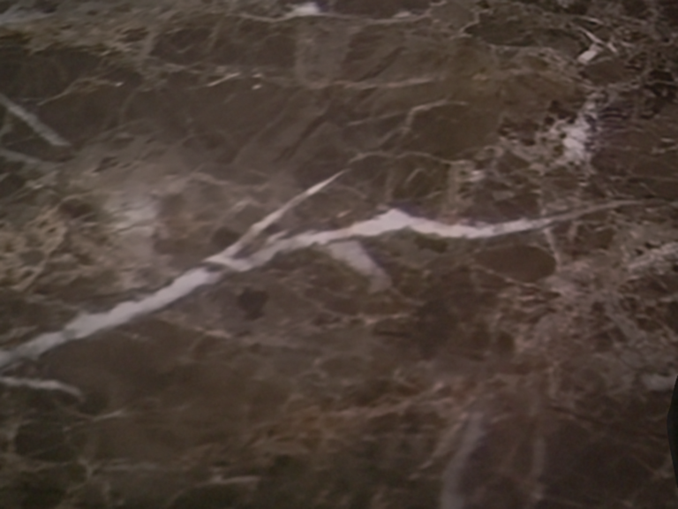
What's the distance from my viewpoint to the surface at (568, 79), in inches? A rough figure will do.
10 inches, roughly.

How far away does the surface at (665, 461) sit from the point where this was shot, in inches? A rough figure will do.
8 inches, roughly.

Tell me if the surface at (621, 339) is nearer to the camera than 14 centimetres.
No.

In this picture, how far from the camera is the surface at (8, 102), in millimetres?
Depth: 232 millimetres.

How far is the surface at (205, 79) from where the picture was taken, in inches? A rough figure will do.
Roughly 10 inches.

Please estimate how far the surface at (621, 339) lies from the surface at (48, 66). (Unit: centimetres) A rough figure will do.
Roughly 18 centimetres in a straight line.

